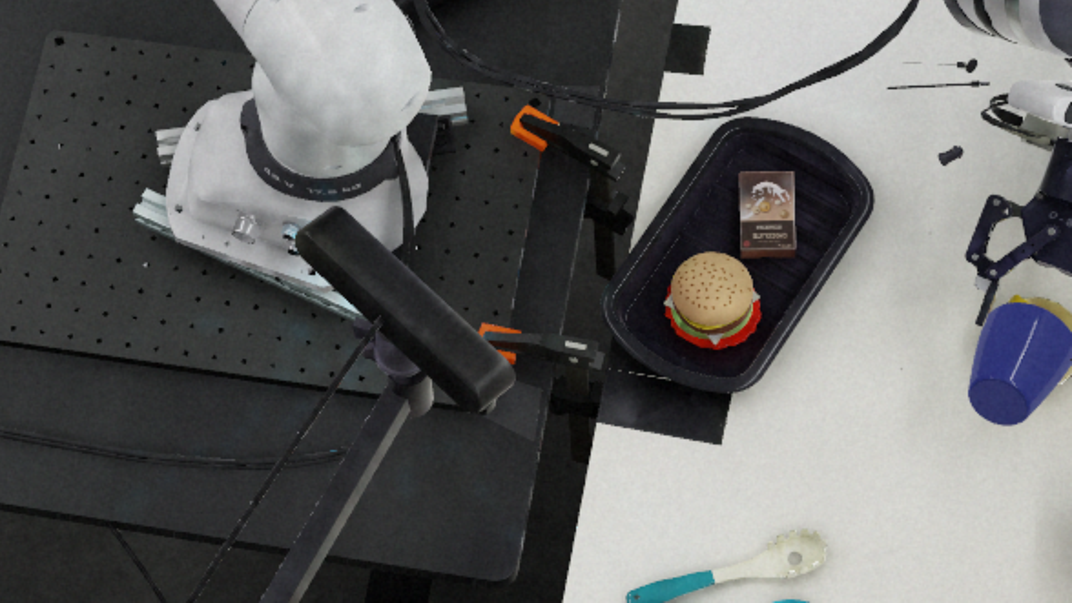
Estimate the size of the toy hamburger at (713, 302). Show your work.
Actual size ≈ 8.2 cm
Edge pixels: (693, 344), (735, 259)
Size in pixels = √((735 − 693)² + (344 − 259)²) = 95 px
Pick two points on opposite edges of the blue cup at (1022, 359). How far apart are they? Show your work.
Actual size ≈ 10.0 cm
Edge pixels: (1006, 426), (1036, 306)
Size in pixels = √((1036 − 1006)² + (426 − 306)²) = 124 px
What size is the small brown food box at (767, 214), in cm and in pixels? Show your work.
Actual size ≈ 7.7 cm
Edge pixels: (767, 171), (767, 256)
Size in pixels = 256 − 171 = 85 px
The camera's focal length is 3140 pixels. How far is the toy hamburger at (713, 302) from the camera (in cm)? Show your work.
Depth = focal length × actual size / size in pixels = 3140 × 8.2 / 95 = 271.0 cm
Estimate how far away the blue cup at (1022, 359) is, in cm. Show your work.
Depth = focal length × actual size / size in pixels = 3140 × 10.0 / 124 = 253.2 cm
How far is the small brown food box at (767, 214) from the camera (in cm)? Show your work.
Depth = focal length × actual size / size in pixels = 3140 × 7.7 / 85 = 284.4 cm
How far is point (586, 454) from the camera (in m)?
2.813
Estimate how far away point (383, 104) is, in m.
2.323
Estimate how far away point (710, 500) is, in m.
2.605
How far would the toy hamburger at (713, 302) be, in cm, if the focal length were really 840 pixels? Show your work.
Depth = focal length × actual size / size in pixels = 840 × 8.2 / 95 = 72.5 cm
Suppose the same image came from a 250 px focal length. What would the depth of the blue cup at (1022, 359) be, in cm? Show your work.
Depth = focal length × actual size / size in pixels = 250 × 10.0 / 124 = 20.2 cm
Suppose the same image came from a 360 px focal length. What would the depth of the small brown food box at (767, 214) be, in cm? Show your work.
Depth = focal length × actual size / size in pixels = 360 × 7.7 / 85 = 32.6 cm
